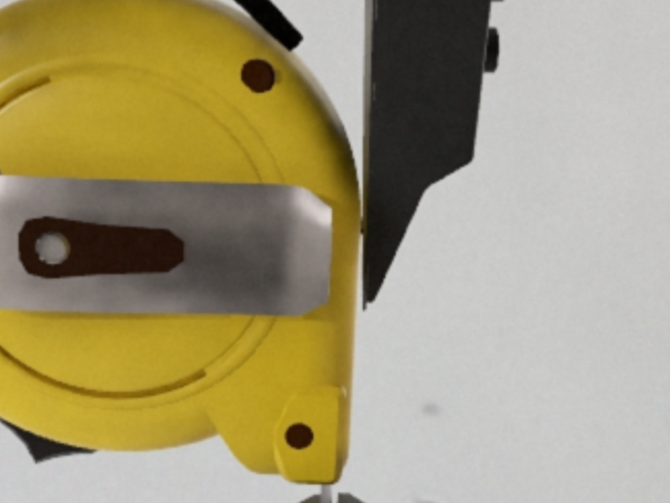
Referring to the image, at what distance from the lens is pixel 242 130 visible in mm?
132

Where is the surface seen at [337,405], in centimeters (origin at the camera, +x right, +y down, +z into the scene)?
(0.0, 2.0, 14.0)

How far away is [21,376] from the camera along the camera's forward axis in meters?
0.140

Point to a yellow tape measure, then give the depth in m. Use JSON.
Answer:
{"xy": [149, 229], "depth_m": 0.131}

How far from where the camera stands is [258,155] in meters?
0.133

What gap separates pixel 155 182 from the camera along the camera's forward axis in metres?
0.131

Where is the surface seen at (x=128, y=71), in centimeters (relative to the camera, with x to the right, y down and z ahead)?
(-2.4, -2.1, 13.1)

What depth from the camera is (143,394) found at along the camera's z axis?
140mm

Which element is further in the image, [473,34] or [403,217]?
[403,217]

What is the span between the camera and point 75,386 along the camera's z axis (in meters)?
0.140

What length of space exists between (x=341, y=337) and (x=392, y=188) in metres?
0.020

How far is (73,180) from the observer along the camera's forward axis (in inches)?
5.11

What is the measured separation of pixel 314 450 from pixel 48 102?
5.5 cm

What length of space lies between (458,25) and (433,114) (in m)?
0.012

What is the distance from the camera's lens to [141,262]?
0.432ft
